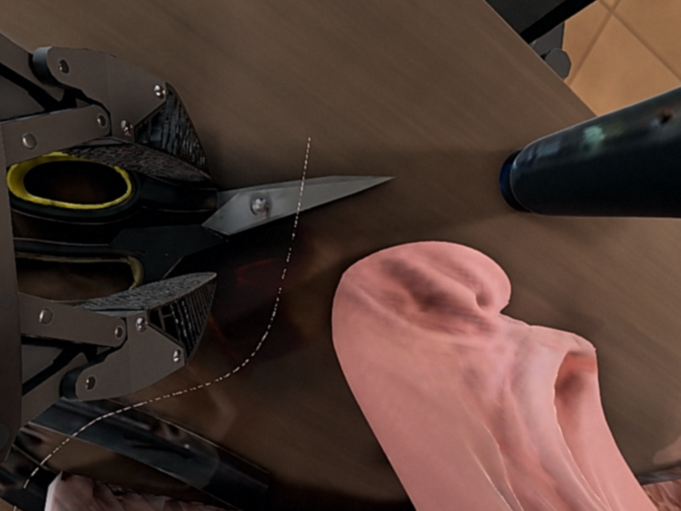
What distance is the spot at x=34, y=429 from the camera at, in inches? Roughly is fine. Answer: The range from the camera to the spot at x=34, y=429 is 8 inches.
Is the spot at x=324, y=0 further away from the camera than the dark cylinder at x=671, y=149? Answer yes or no. Answer: yes
Give the depth of the spot at x=183, y=358 relative to the camera. Report lengths in inches. Roughly is fine. Answer: Relative to the camera, the spot at x=183, y=358 sits at a depth of 6 inches.
Tell me the distance between the dark cylinder at x=671, y=149 and the scissors at x=157, y=248. Report lengths in inches. Roughly is fine. Answer: The scissors at x=157, y=248 lies at a distance from the dark cylinder at x=671, y=149 of about 8 inches.
Looking at this photo, what's the depth of the spot at x=12, y=304, in inches? Roughly is fine. Answer: The depth of the spot at x=12, y=304 is 3 inches.
